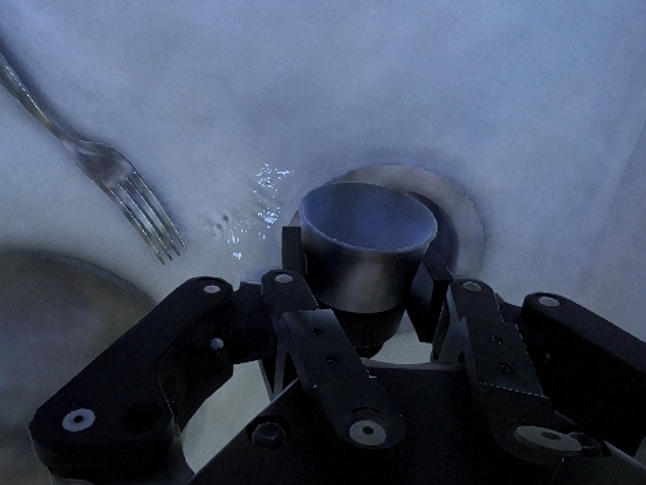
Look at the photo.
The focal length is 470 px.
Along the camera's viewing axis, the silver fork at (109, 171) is 236 mm out.
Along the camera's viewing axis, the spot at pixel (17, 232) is 252 mm out.
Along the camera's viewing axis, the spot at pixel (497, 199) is 262 mm out.
